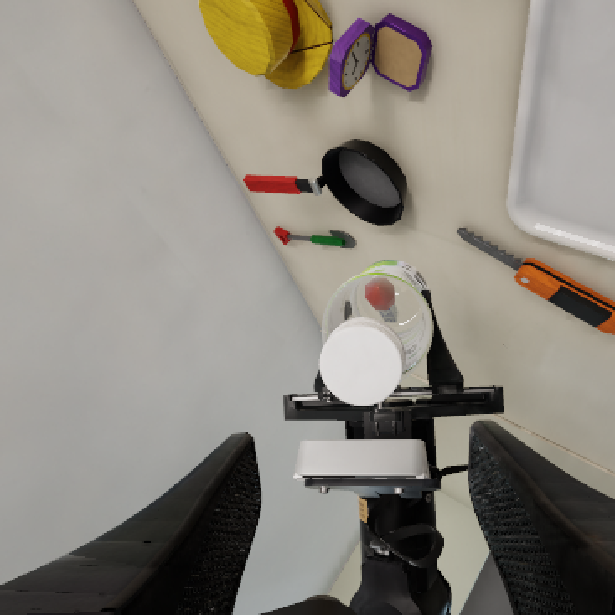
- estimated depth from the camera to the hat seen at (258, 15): 361 millimetres
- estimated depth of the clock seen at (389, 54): 348 millimetres
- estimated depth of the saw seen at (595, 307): 401 millimetres
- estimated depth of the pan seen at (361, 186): 512 millimetres
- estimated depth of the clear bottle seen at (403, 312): 237 millimetres
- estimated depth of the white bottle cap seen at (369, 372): 204 millimetres
